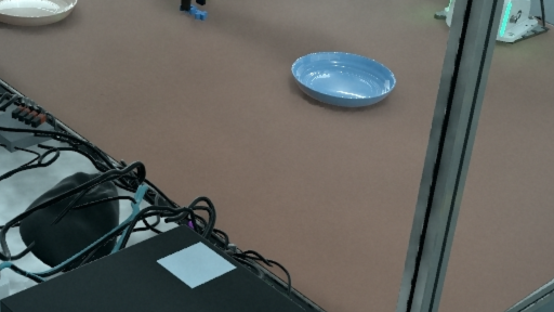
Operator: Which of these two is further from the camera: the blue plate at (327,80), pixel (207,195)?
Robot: The blue plate at (327,80)
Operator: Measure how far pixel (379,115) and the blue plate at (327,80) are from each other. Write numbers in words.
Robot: Fifteen centimetres
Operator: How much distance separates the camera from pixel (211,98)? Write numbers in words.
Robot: Two hundred eight centimetres
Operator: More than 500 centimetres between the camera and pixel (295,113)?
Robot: No
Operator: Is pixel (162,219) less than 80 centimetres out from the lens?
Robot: No
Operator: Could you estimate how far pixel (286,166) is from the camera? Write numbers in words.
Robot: One hundred eighty-nine centimetres
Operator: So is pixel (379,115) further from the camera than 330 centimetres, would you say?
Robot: No
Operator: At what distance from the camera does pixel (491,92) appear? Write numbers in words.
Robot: Two hundred twenty-three centimetres
